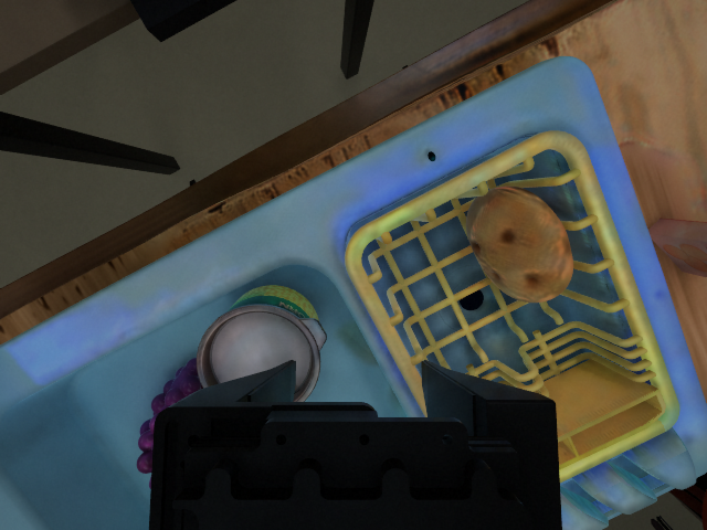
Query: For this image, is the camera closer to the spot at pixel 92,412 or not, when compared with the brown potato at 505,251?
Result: no
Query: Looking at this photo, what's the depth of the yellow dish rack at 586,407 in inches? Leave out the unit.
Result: 8.5
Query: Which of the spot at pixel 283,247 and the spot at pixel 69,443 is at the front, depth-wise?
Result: spot at pixel 283,247
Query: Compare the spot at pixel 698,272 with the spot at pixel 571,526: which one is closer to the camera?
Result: spot at pixel 571,526
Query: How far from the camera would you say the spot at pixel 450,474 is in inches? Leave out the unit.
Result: 3.5
